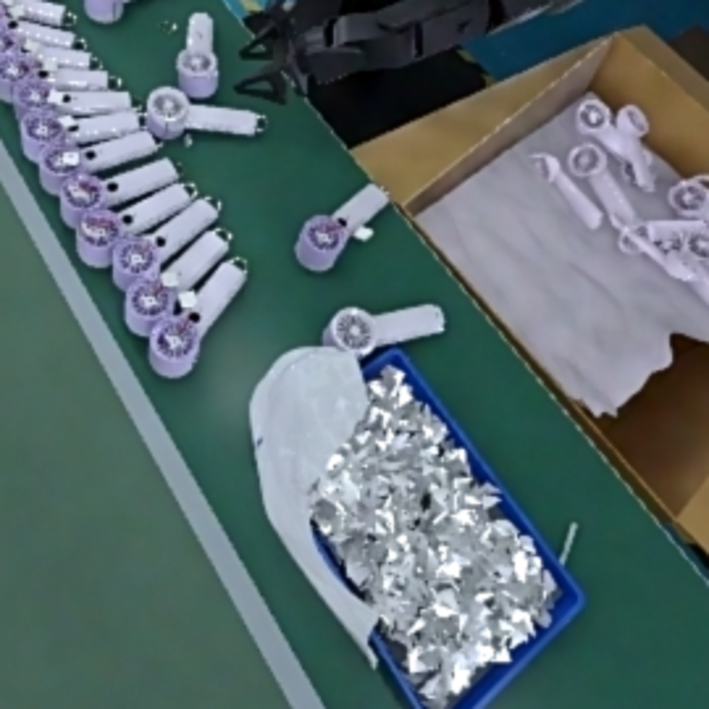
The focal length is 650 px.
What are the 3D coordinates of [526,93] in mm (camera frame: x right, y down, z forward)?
(316, -491, 1159)

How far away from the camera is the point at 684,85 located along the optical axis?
3.995ft

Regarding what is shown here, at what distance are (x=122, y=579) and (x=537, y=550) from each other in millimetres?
495

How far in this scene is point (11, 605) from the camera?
0.769 m

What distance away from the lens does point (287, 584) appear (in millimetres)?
839

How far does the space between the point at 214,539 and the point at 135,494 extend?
0.358ft

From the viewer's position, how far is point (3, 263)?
0.860 meters

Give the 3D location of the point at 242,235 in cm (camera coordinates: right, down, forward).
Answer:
(-17.0, -18.8, 94.9)

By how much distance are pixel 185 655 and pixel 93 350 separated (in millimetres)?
368

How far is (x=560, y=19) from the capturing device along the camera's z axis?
230.7cm

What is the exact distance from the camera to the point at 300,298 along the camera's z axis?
37.08 inches

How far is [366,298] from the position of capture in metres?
0.965

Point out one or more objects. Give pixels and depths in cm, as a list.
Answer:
- handheld fan (174,337): 83.6 cm
- fan shell (174,119): 91.8 cm

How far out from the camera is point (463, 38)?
85.7 centimetres

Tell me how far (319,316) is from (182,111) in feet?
1.253
